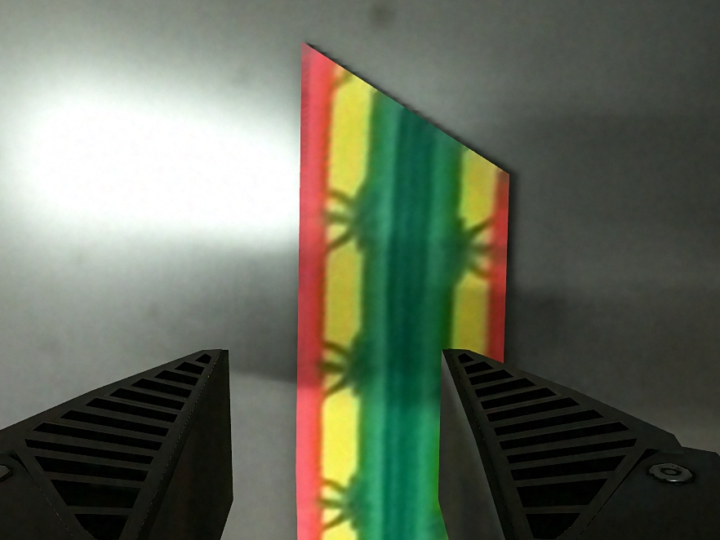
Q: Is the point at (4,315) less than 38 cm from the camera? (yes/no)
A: Yes.
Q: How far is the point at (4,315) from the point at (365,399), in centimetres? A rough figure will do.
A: 8 cm.
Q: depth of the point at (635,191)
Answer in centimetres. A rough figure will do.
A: 20 cm.
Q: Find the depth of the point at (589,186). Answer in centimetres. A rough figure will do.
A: 20 cm.
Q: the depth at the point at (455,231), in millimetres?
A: 201 mm.
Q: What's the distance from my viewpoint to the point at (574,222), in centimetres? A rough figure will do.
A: 20 cm.
